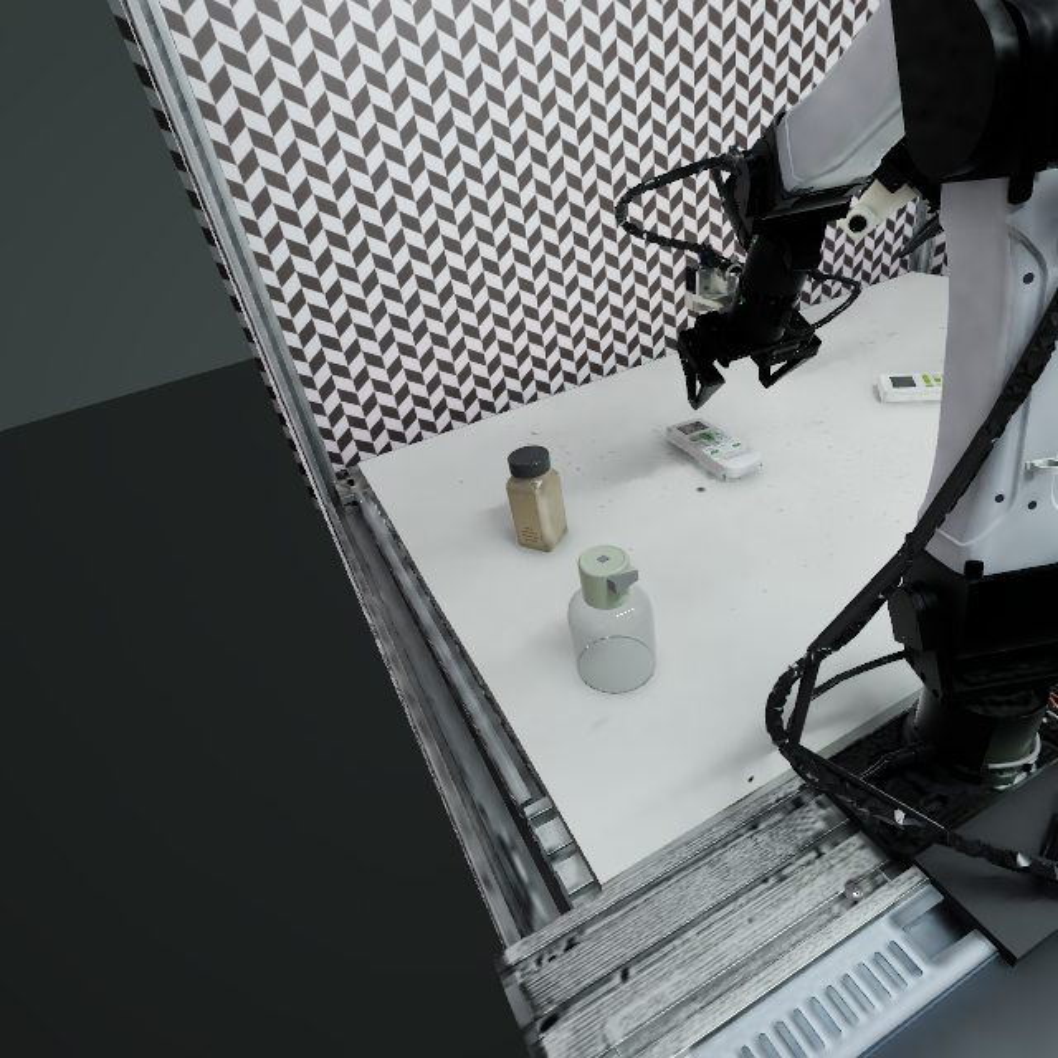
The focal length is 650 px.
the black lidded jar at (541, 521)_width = 6 centimetres
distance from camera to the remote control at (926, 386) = 83 centimetres
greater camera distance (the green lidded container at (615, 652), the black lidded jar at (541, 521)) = The black lidded jar
